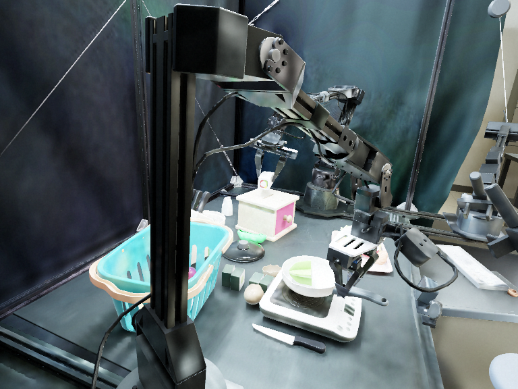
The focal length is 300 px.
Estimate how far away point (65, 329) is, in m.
0.53
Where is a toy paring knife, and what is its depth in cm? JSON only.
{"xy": [309, 345], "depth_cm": 51.7}
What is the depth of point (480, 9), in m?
0.99
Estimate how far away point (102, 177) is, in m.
0.73
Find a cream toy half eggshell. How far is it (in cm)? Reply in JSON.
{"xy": [254, 292], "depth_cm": 60.3}
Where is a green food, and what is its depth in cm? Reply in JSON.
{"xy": [303, 269], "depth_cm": 59.7}
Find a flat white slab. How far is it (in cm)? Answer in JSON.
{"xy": [473, 273], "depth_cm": 124.4}
